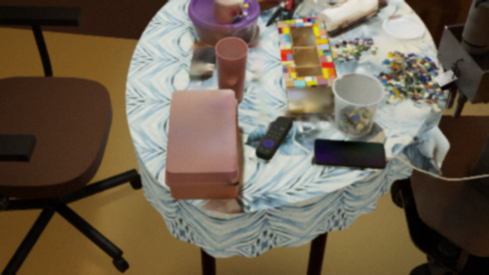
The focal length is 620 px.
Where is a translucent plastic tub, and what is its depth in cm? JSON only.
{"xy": [355, 97], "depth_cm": 148.3}
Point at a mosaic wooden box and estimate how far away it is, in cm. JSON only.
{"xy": [306, 53], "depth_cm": 160.3}
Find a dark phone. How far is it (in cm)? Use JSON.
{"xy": [360, 158], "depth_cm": 139.3}
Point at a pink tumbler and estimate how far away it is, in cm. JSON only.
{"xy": [230, 70], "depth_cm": 143.7}
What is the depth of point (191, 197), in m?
1.309
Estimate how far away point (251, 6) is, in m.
1.725
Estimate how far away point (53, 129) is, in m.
1.876
